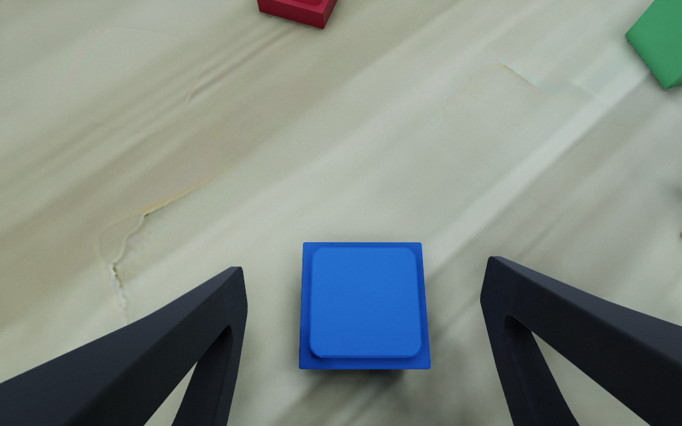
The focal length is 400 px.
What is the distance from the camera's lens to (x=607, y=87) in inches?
6.82

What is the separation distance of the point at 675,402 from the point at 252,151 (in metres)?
0.14

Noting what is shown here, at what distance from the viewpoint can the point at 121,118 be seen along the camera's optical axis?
0.17m

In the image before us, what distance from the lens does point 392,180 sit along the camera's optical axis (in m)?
0.16

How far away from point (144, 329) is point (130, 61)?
0.510 feet

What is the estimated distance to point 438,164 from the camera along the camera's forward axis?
16.0 centimetres

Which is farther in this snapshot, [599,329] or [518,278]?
[518,278]

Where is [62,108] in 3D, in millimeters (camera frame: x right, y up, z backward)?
(-115, 44, -168)

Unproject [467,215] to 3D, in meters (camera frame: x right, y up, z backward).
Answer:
(0.047, -0.001, -0.152)

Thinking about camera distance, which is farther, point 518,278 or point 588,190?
point 588,190

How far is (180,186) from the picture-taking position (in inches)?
6.12

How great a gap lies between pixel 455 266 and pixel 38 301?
0.15 m

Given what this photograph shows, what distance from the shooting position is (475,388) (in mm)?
131

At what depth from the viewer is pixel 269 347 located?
0.442ft

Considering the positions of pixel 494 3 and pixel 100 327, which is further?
pixel 494 3

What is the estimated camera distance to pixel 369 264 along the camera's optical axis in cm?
10.1

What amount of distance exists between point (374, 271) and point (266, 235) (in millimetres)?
60
